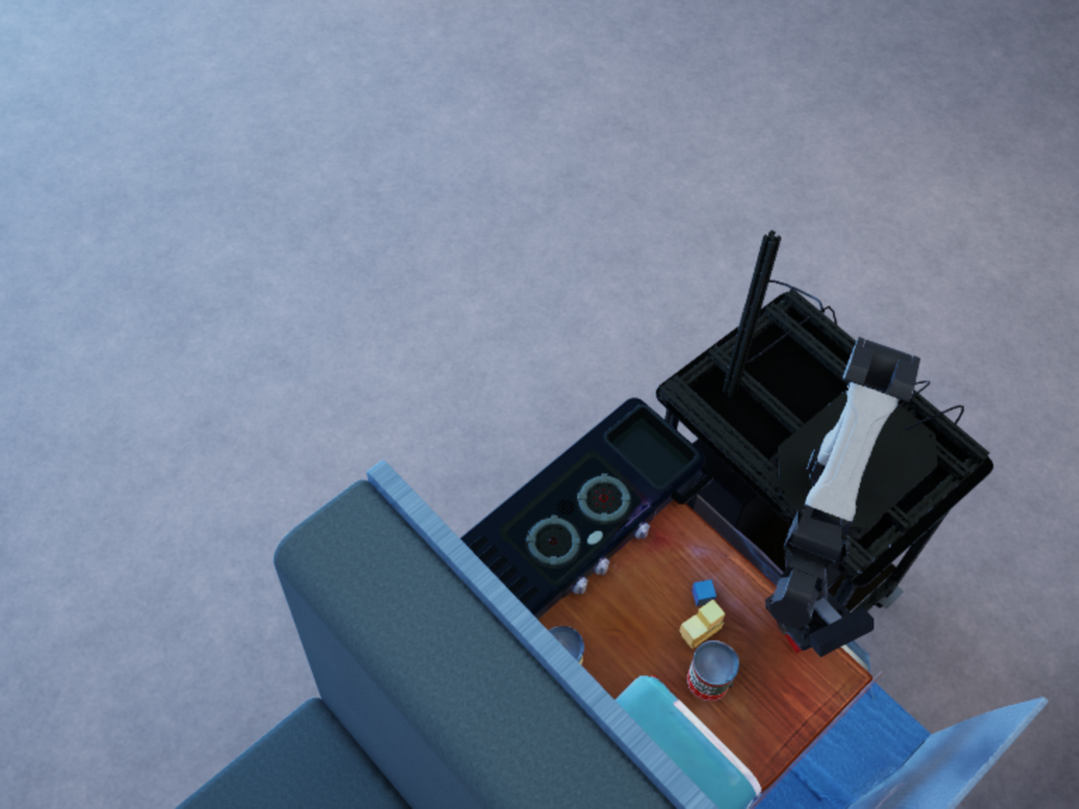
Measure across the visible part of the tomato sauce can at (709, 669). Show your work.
True span ~ 6.5 cm
Endpoints: (691, 662), (733, 679)
Span in pixels = sqrt((733 - 691)**2 + (679 - 662)**2) = 45 px
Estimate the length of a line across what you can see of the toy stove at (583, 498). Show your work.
True span ~ 18.4 cm
Endpoints: (552, 460), (622, 546)
Span in pixels = sqrt((622 - 552)**2 + (546 - 460)**2) = 111 px
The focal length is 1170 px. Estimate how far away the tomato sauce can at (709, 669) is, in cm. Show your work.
Distance = focal length * true span / span in pixels = 1170 * 6.5 / 45 = 169.0 cm
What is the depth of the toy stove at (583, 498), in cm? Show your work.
Distance = focal length * true span / span in pixels = 1170 * 18.4 / 111 = 193.9 cm
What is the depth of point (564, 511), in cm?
189.1
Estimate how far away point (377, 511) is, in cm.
160.1
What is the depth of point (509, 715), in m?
1.456
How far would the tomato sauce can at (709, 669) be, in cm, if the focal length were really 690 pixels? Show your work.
Distance = focal length * true span / span in pixels = 690 * 6.5 / 45 = 99.7 cm
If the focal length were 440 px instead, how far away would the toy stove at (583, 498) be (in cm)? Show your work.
Distance = focal length * true span / span in pixels = 440 * 18.4 / 111 = 72.9 cm
